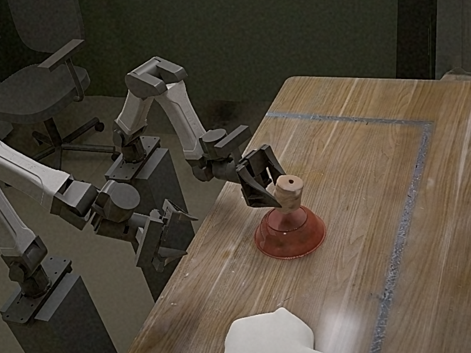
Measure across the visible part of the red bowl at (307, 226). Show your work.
Actual size ≈ 16.4 cm
Opposite edges: (254, 236), (326, 229)
Size in pixels = sqrt((326 - 254)^2 + (236 - 229)^2) = 72 px
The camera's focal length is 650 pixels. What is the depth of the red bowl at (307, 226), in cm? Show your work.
Depth = focal length * actual size / size in pixels = 650 * 16.4 / 72 = 148.1 cm
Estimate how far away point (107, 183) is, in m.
1.19
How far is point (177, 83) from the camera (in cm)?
148.8
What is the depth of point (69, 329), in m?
1.51
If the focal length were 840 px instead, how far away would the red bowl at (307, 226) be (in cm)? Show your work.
Depth = focal length * actual size / size in pixels = 840 * 16.4 / 72 = 191.3 cm
